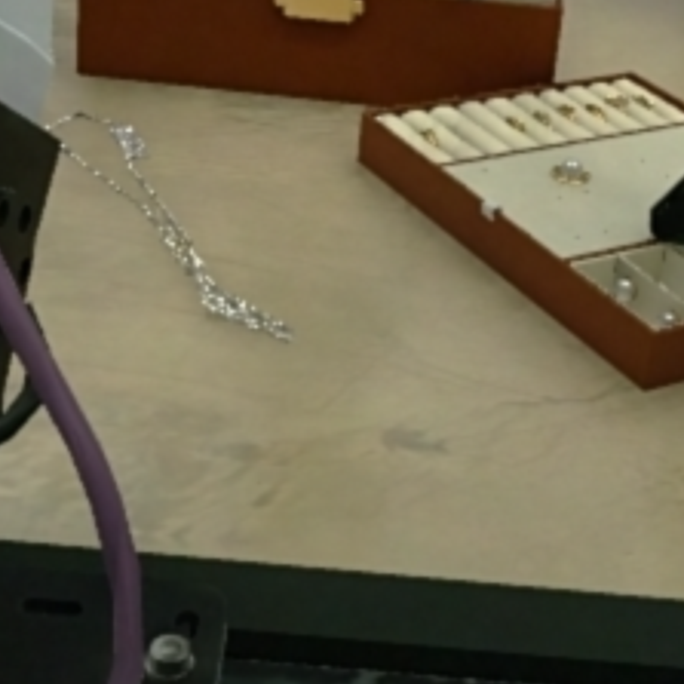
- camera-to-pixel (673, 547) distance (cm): 56
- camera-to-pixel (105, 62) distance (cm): 84
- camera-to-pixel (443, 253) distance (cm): 72
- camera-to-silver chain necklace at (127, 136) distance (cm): 79
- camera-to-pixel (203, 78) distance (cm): 84
